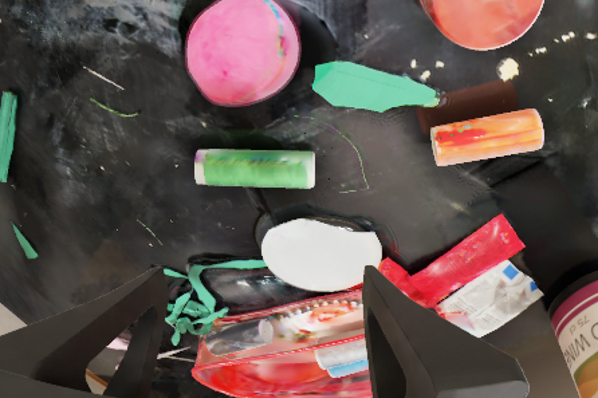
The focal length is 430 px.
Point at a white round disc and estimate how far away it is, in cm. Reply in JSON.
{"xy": [333, 266], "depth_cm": 24.3}
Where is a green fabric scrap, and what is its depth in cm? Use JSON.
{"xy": [357, 89], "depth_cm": 18.8}
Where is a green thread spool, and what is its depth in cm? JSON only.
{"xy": [224, 161], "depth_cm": 19.5}
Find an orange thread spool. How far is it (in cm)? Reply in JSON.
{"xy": [520, 131], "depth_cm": 17.4}
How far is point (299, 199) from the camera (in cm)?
22.5
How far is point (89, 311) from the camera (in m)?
0.10
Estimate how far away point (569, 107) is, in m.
0.19
